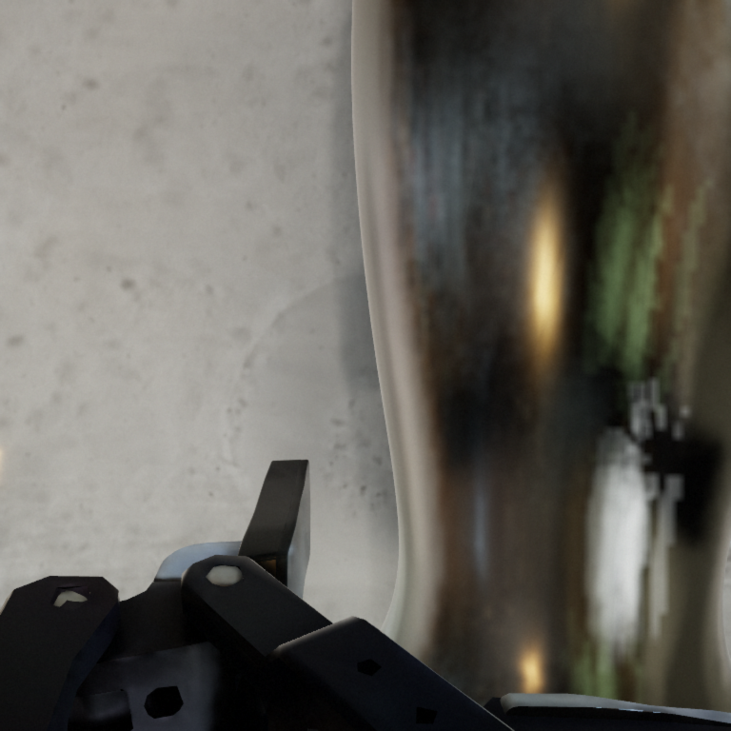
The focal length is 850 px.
**Are my finger tips less than 20cm off from the spot at [187, 6]? (yes/no)**
Yes

**Does the hand's line of travel pass the spot at [215, 378] at a distance of 4cm or less? (yes/no)**
No

**From the fingertips, how far forward (along the gripper axis) is the spot at [35, 345]? In centimeters, please.**
The forward offset of the spot at [35, 345] from the gripper's fingertips along the tool axis is 4.2cm.

**What's the range from the camera to the spot at [215, 378]? In centimeters, please.**
From the viewpoint of this photo, the spot at [215, 378] is 21.3cm away.

**The spot at [35, 345] is to the right of the end effector, true? (yes/no)**
No

